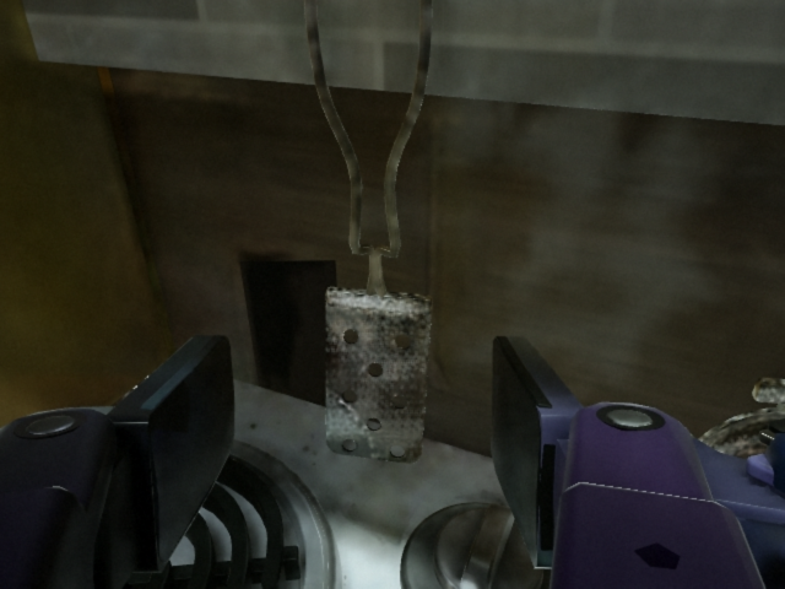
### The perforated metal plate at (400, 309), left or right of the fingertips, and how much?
Right: 8 mm.

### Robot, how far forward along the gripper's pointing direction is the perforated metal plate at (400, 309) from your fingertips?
42 mm.

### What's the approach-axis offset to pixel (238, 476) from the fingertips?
90 mm.

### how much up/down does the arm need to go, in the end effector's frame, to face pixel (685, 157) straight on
Up: 44 mm.

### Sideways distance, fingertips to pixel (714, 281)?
Right: 98 mm.

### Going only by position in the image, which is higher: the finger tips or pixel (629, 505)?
The finger tips.

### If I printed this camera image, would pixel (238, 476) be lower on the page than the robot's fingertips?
Yes.

